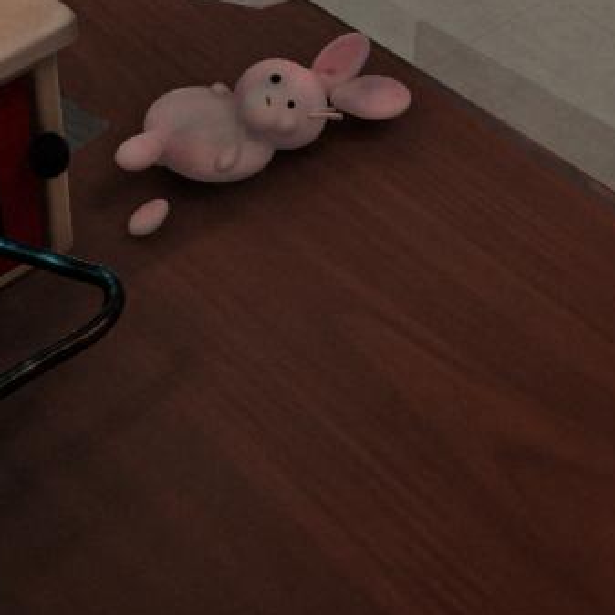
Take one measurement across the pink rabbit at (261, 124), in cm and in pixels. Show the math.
Physical size ≈ 3.2 cm
Edges: (244, 71), (271, 154)
Apparent size = sqrt((271 - 244)^2 + (154 - 71)^2) = 87 px
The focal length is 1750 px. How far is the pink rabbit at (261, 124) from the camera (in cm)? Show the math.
Distance = focal length * physical size / apparent size = 1750 * 3.2 / 87 = 64.4 cm
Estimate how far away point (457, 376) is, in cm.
57.2
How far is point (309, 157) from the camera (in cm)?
64.7
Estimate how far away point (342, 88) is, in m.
0.65
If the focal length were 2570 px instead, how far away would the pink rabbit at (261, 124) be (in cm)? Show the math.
Distance = focal length * physical size / apparent size = 2570 * 3.2 / 87 = 94.5 cm
